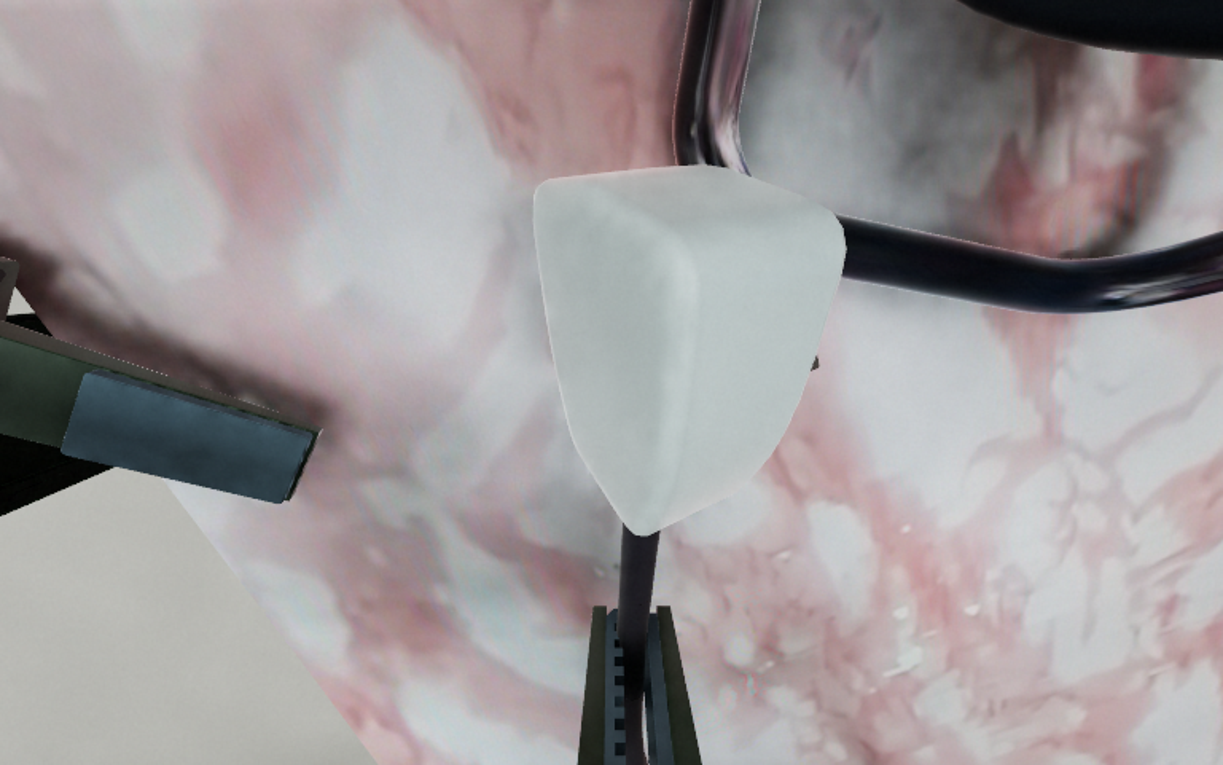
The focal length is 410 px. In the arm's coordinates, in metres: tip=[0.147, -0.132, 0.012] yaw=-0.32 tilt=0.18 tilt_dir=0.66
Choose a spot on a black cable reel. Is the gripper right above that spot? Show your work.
Black cable reel: at (1183, 260)
Going straight down, the gripper lands at: (611, 523)
Gap right in the picture ≈ 0.171 m
Gap up in the picture ≈ 0.097 m
Picture right, in the arm's axes = (cos(yaw), sin(yaw)) = (cos(-0.32), sin(-0.32)) = (0.949, -0.315)
Picture up, in the arm's axes = (-sin(yaw), cos(yaw)) = (0.315, 0.949)
Move = gap right × picture right + gap up × picture up = 0.171 × (0.949, -0.315) + 0.097 × (0.315, 0.949) = (0.193, 0.038) m
Goal = tip + move = (0.147, -0.132) + (0.193, 0.038) = (0.340, -0.094) m
Distance to move = √(0.193² + 0.038²) = 0.197 m
Lined up (within 0.02 m)? 0.197 ≥ 0.02, so no
